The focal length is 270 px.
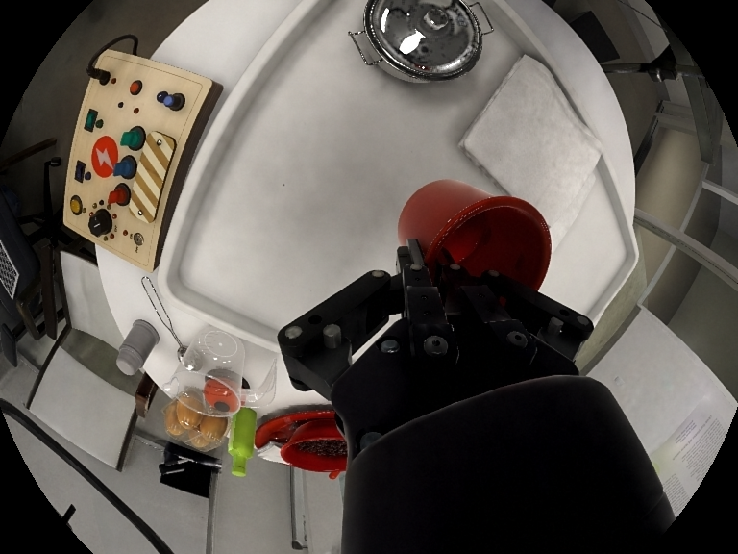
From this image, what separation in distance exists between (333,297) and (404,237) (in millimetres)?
97

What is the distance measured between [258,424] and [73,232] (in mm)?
1395

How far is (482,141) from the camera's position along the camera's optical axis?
0.214m

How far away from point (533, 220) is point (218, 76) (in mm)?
270

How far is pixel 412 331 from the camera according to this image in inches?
3.02

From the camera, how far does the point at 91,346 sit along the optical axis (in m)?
0.734

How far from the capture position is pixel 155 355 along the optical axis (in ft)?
0.971

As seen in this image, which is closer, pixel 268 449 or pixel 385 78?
pixel 385 78

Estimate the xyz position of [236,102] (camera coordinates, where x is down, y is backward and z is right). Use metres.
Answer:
(-0.133, -0.159, -0.101)

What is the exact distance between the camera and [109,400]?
588mm

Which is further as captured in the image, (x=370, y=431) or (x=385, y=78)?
(x=385, y=78)

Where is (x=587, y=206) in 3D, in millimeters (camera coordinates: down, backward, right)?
(-102, -291, 316)

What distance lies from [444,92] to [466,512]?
0.900ft

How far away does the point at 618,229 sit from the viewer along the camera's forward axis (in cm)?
32.6

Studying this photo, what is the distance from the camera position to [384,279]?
116 mm

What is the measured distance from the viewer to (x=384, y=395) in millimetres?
67

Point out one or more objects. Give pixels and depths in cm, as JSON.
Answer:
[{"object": "white folded cloth", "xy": [565, 151], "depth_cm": 22.5}, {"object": "red bowl", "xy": [307, 461], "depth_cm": 41.5}, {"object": "clear measuring cup", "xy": [207, 365], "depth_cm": 22.5}, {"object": "green bottle", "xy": [241, 452], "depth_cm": 30.1}, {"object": "chair", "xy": [105, 421], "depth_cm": 53.2}, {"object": "wooden busy board", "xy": [155, 122], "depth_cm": 14.9}]

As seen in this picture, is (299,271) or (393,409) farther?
(299,271)
